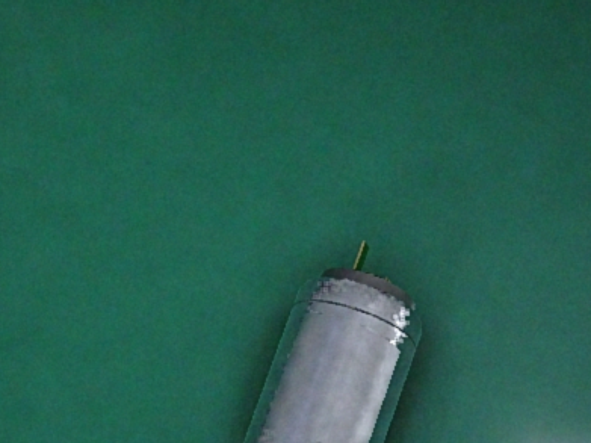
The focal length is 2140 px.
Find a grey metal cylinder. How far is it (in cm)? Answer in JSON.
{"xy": [340, 405], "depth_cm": 33.2}
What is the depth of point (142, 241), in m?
0.36
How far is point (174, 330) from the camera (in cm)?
35.7
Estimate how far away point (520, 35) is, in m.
0.37
